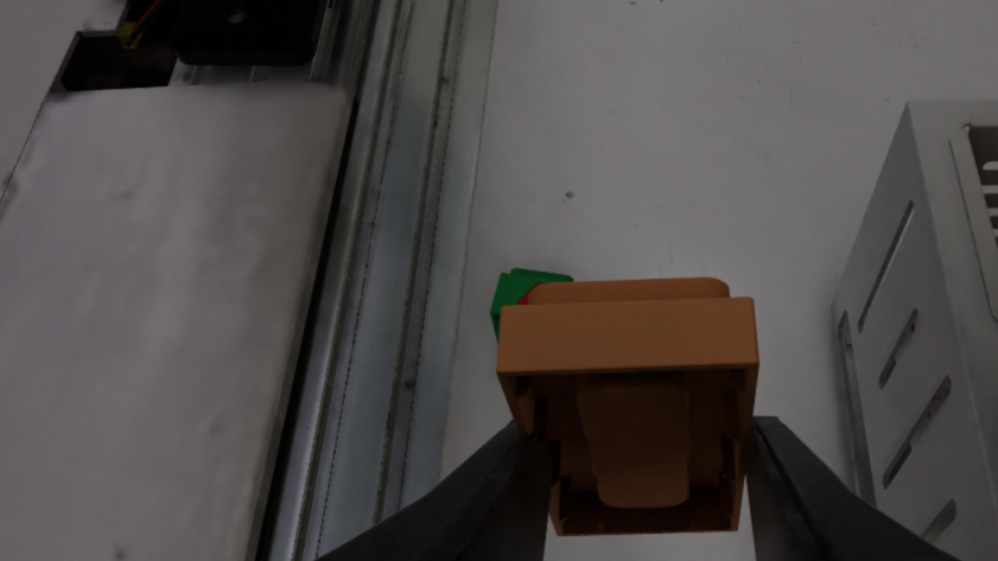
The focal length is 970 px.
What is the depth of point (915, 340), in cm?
30.6
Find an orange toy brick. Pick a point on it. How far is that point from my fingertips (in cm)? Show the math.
Where the fingertips would meet: pixel (637, 406), depth ≈ 14.3 cm
Orange toy brick: pixel (628, 450), depth ≈ 14.2 cm
Forward = object depth − fingertip depth = 14.2 − 14.3 = -0.1 cm
Right of the fingertips ≈ -0.1 cm
Down from the fingertips ≈ 0.6 cm
Straight-line distance = √(forward² + right² + down²) = √((-0.1)² + (-0.1)² + 0.6²) = 0.6 cm
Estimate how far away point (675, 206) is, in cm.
45.4
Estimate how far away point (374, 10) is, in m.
0.547
